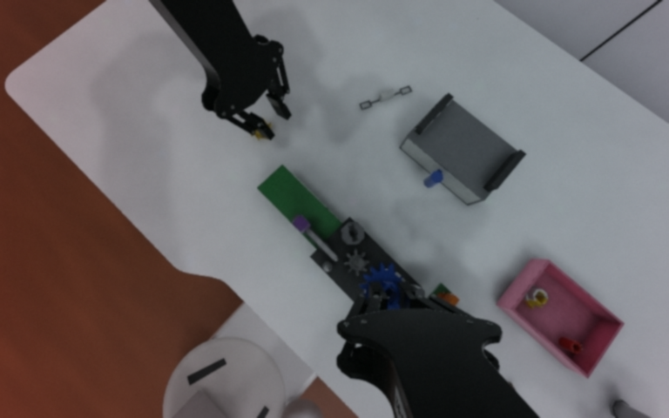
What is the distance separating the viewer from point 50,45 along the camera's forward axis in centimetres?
33.4

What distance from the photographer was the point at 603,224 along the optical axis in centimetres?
29.9

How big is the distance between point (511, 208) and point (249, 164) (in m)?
0.343

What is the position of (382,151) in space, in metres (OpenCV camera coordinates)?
(0.064, -0.076, 0.312)

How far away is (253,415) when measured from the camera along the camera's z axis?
2.045 ft

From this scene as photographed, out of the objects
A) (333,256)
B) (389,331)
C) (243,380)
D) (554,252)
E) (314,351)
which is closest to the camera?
(389,331)

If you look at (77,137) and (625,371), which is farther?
(77,137)

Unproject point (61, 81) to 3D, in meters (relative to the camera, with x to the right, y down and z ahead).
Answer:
(-0.377, -0.176, 0.324)

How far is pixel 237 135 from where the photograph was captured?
0.314 metres

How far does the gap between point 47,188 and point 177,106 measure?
1.296 metres

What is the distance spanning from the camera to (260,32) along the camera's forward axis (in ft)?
1.121

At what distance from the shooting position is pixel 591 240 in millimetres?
295

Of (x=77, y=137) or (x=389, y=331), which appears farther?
(x=77, y=137)

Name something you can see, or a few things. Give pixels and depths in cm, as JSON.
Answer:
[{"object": "link", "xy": [389, 94], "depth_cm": 31.3}, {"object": "tub", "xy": [579, 313], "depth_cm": 27.5}]

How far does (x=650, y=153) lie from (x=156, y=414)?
1525 mm

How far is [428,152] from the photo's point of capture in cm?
27.5

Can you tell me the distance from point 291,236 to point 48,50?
439 mm

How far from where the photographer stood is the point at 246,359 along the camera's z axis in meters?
0.647
